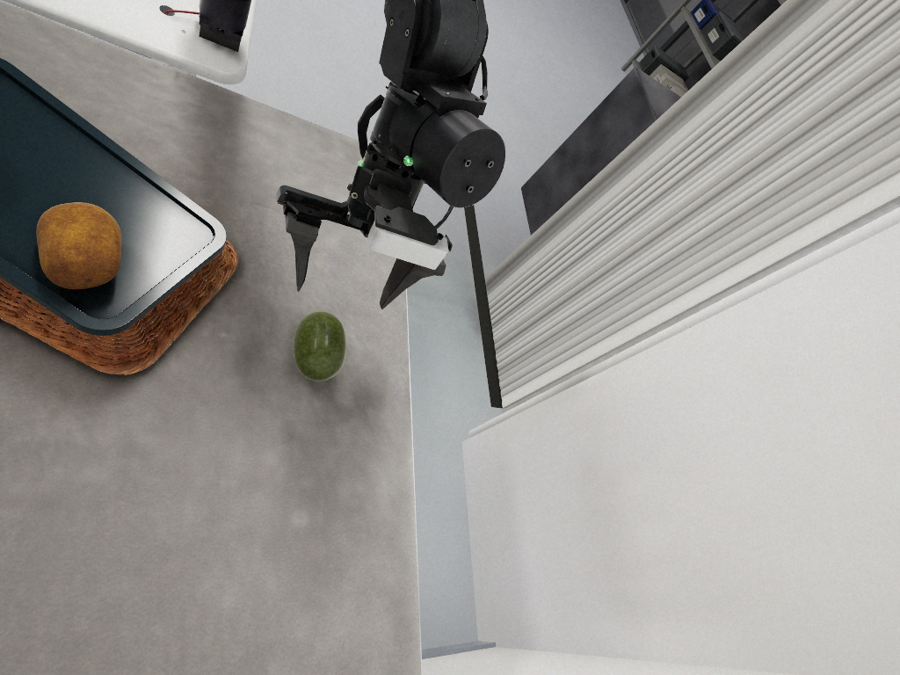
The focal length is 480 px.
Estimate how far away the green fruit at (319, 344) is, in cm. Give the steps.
True span ≈ 8.0 cm
Edge pixels: (319, 311), (319, 381)
Apparent span = 381 - 311 = 70 px
Distance = focal length * true span / apparent span = 480 * 8.0 / 70 = 54.9 cm
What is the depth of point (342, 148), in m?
0.737
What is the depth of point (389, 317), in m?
0.644
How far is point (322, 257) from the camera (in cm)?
62.9
